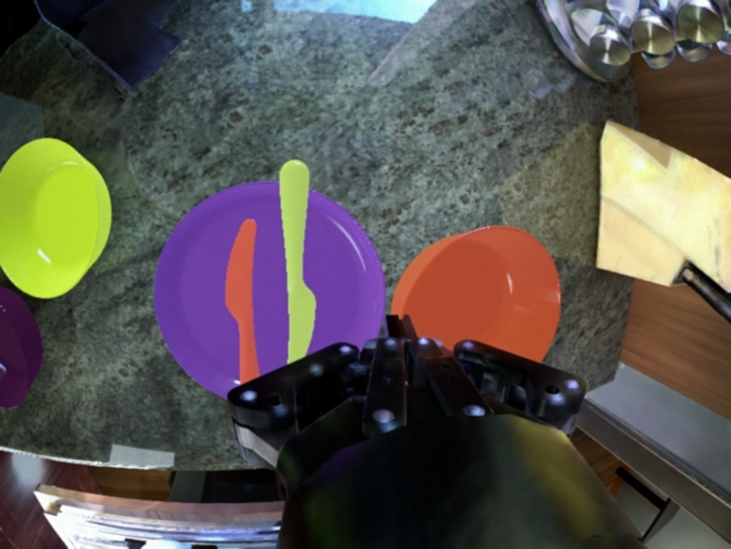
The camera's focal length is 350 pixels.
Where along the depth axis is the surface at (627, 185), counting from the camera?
30 cm
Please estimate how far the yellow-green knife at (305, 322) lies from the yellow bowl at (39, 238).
26 cm
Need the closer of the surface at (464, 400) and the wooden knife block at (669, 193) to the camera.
the surface at (464, 400)
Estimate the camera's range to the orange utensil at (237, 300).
26 cm
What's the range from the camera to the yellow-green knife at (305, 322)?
28 cm
